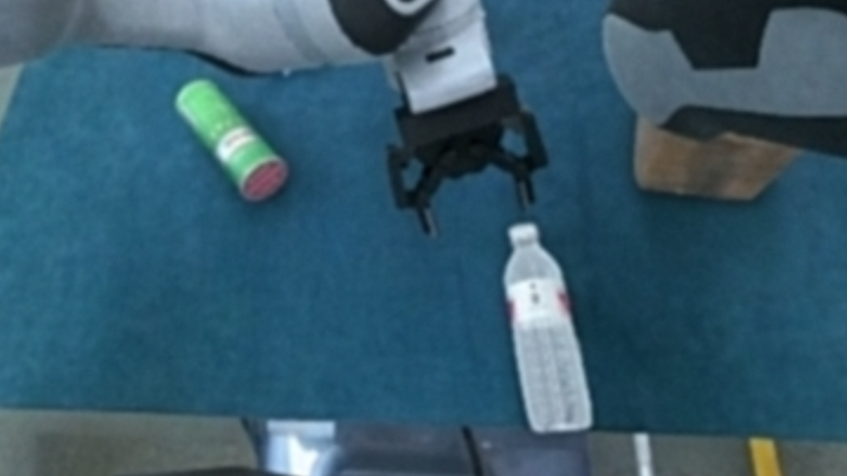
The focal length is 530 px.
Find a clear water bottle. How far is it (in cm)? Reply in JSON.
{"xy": [559, 375], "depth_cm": 52.9}
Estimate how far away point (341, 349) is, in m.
0.65
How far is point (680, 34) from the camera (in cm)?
19.6
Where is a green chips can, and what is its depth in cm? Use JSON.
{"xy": [218, 129], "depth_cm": 73.7}
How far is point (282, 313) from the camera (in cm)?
68.9
